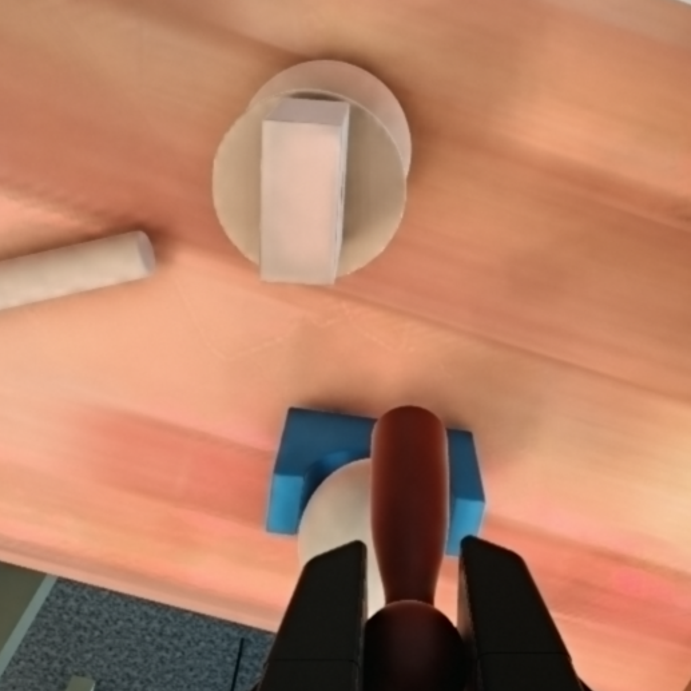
[request] What's the sideways correction so the jaws line up with the white block at [292, 243]? Give it in cm. Count right as positive.
[reply] -2.0
[request] Measure how far the white block at [292, 243] sits above or below the gripper's centerline in the wrist view. Give it in cm. Use signs: + is down.
[reply] -5.5
[request] After going 1 cm forward, am I still short of the white block at [292, 243]? Write 1 for yes and 0 for no.
[reply] 1
